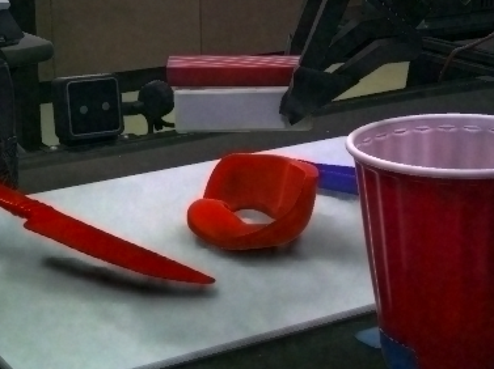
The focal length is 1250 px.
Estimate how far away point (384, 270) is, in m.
0.540
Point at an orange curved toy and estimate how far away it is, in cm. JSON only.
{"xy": [270, 182], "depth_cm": 76.8}
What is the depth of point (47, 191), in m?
0.826
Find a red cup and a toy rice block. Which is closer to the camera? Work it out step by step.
Red cup: at (481, 196), depth: about 50.8 cm
Toy rice block: at (201, 109), depth: about 63.6 cm
Compare the depths: 50.8 < 63.6
Closer: red cup
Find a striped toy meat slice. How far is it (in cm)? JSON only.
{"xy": [201, 68], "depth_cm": 63.4}
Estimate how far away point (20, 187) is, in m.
0.852
